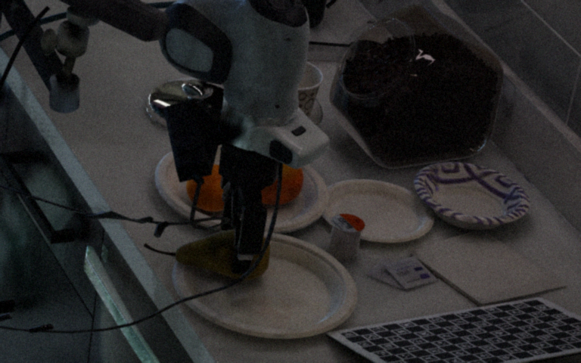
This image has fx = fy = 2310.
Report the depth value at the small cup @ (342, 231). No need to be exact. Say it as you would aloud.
two hundred eighty-five centimetres
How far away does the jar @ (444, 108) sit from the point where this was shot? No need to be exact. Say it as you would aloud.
three hundred five centimetres
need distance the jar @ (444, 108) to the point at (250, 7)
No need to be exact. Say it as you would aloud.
fifty-three centimetres
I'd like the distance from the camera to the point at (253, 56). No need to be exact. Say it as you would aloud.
two hundred sixty-one centimetres
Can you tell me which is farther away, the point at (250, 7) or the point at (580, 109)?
the point at (580, 109)
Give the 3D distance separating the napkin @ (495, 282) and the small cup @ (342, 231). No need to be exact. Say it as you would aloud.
twenty centimetres
